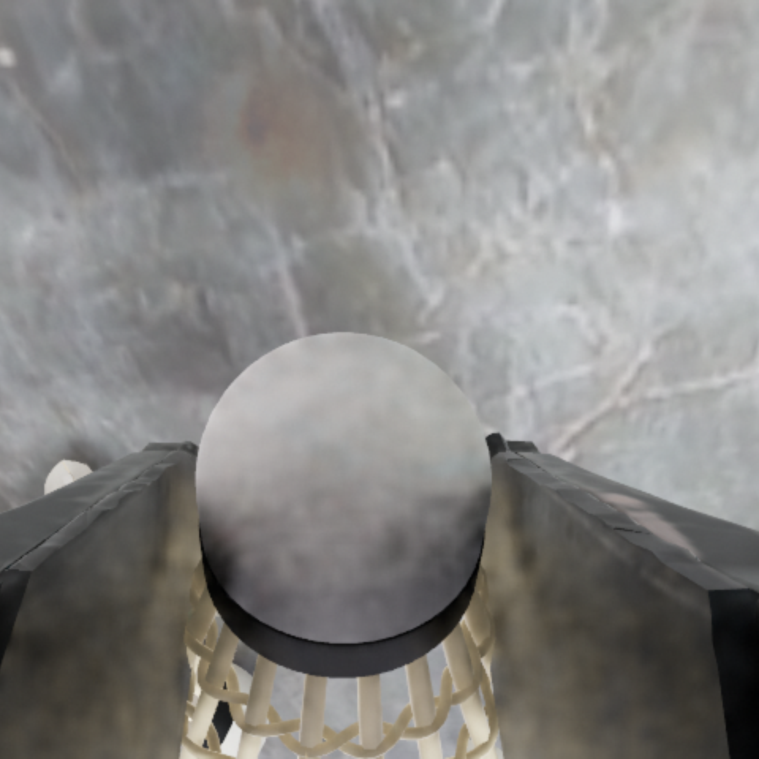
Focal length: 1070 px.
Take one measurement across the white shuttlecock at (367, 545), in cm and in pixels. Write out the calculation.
Actual size: about 2.4 cm
Endpoints: (200, 545), (483, 545)
Size in pixels = 483 - 200 = 283 px
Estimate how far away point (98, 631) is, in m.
0.075
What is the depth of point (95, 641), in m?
0.074
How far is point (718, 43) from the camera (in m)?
0.139
